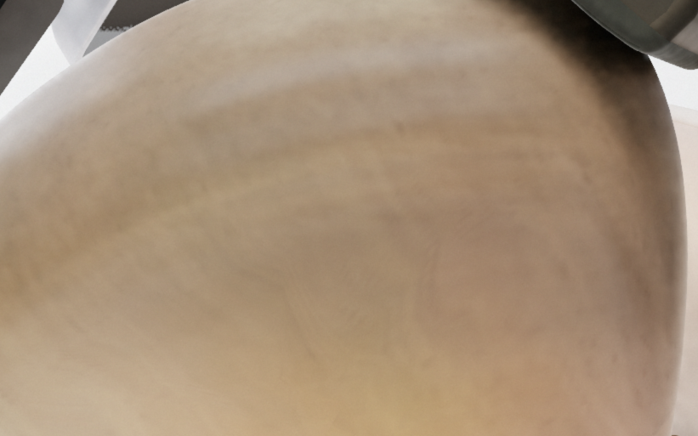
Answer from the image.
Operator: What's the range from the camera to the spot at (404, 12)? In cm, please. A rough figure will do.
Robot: 7
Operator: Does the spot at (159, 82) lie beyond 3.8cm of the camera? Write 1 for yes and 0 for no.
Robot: 1
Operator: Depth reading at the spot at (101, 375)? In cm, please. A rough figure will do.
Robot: 8
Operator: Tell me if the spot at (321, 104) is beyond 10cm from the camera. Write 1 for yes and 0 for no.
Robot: 0
